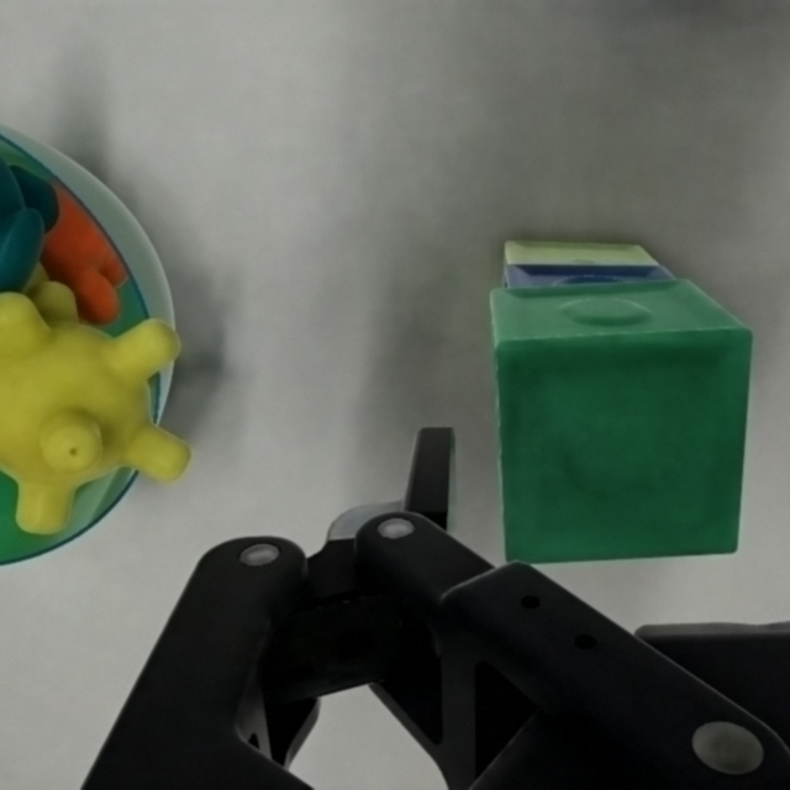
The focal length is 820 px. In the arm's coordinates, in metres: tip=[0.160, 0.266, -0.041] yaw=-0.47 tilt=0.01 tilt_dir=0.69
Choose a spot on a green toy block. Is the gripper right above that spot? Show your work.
Green toy block: pixel (637, 395)
Going straight down, the gripper lands at: (635, 436)
Offset right in the picture ≈ 0.000 m
Offset up in the picture ≈ 0.009 m
Picture right, in the arm's axes = (cos(yaw), sin(yaw)) = (cos(-0.47), sin(-0.47)) = (0.892, -0.453)
Picture up, in the arm's axes = (-sin(yaw), cos(yaw)) = (0.453, 0.892)
Move = offset right * picture right + offset up * picture up = 0.000 * (0.892, -0.453) + 0.009 * (0.453, 0.892) = (0.004, 0.008) m
New position = tip + move = (0.160, 0.266) + (0.004, 0.008) = (0.164, 0.274) m
Distance to move = sqrt(0.004^2 + 0.008^2) = 0.009 m
Lined up (within 0.02 m)? 0.009 < 0.02, so yes
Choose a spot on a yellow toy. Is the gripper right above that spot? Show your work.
Yellow toy: pixel (80, 389)
Going straight down, the gripper lands at: (635, 436)
Offset right in the picture ≈ -0.143 m
Offset up in the picture ≈ -0.006 m, ignoring height (the point only appears above the landing spot because of the viewpoint)
Picture right, in the arm's axes = (cos(yaw), sin(yaw)) = (cos(-0.47), sin(-0.47)) = (0.892, -0.453)
Picture up, in the arm's axes = (-sin(yaw), cos(yaw)) = (0.453, 0.892)
Move = offset right * picture right + offset up * picture up = -0.143 * (0.892, -0.453) + (-0.006) * (0.453, 0.892) = (-0.130, 0.059) m
New position = tip + move = (0.160, 0.266) + (-0.130, 0.059) = (0.030, 0.325) m
Distance to move = sqrt((-0.130)^2 + 0.059^2) = 0.143 m
Lined up (within 0.02 m)? 0.143 >= 0.02, so no
